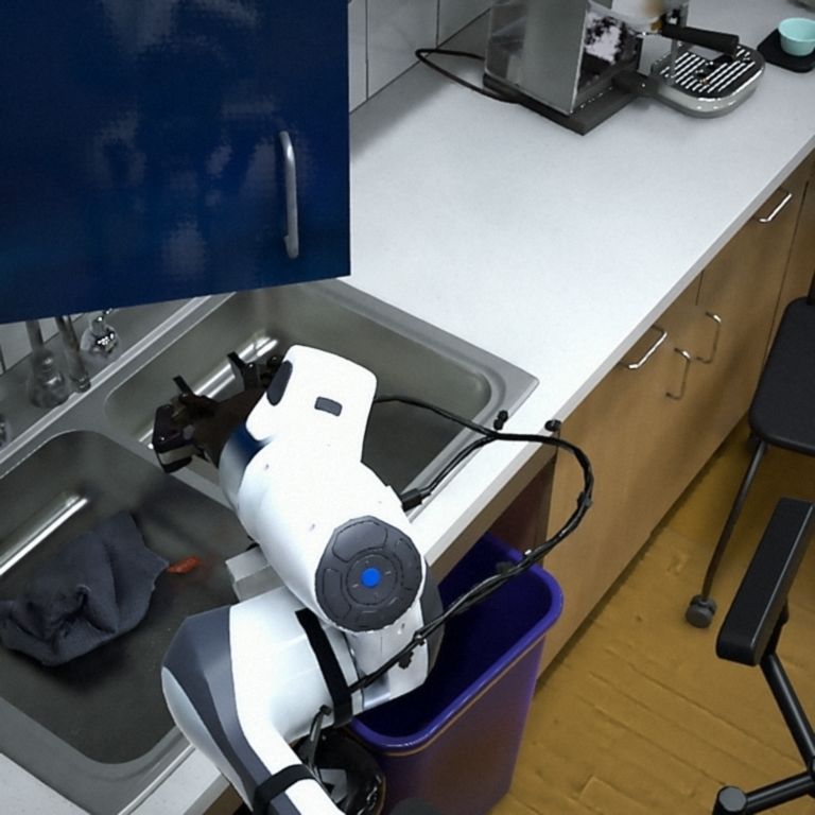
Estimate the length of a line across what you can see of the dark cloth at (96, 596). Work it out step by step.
Physical span ~ 13.9 cm
Edge pixels: (57, 552), (127, 632)
Span in the image = sqrt((127 - 57)**2 + (632 - 552)**2) = 106 px
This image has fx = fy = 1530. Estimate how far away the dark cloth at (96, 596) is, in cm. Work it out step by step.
Distance = focal length * physical span / span in the image = 1530 * 13.9 / 106 = 200.6 cm
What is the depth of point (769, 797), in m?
1.236
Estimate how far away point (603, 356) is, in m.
2.072
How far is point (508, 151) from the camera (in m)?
2.411
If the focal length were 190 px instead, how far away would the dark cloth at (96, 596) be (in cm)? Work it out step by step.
Distance = focal length * physical span / span in the image = 190 * 13.9 / 106 = 24.9 cm
